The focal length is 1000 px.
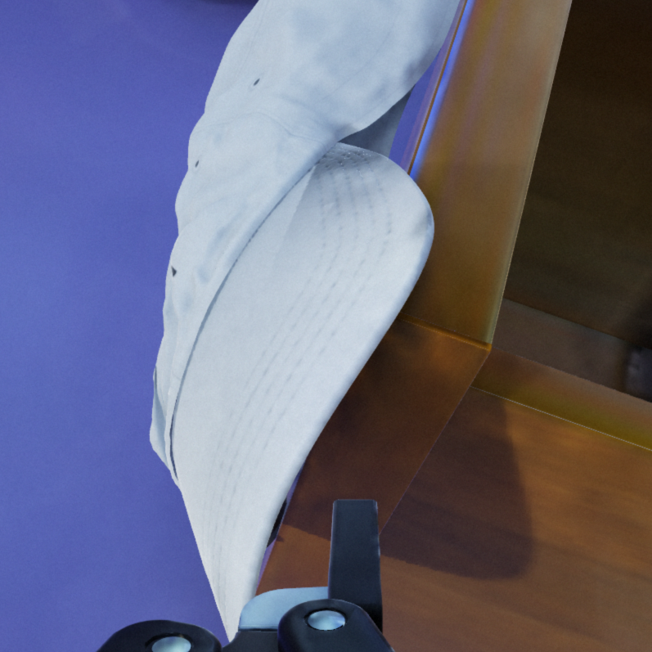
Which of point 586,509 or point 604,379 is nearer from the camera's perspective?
point 586,509

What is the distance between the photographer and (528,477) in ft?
0.920

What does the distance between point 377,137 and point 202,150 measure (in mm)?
80

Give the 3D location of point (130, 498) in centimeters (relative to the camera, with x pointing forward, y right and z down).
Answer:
(65.1, -12.8, 11.3)

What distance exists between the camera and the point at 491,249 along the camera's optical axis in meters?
0.257

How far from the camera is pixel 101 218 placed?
0.774 meters

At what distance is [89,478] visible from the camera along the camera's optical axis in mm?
654

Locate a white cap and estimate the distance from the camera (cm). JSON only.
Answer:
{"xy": [316, 284], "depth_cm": 23.5}

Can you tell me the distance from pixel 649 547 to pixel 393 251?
134mm

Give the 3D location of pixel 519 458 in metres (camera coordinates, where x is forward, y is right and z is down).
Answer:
(0.274, 0.054, 0.037)

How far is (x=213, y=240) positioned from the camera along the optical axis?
281 mm

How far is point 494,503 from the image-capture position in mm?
298

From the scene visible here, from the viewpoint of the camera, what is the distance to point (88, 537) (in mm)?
631

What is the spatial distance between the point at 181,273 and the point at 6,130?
1.912ft

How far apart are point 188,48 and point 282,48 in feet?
1.957

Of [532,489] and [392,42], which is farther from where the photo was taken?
[392,42]

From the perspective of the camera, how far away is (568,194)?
668mm
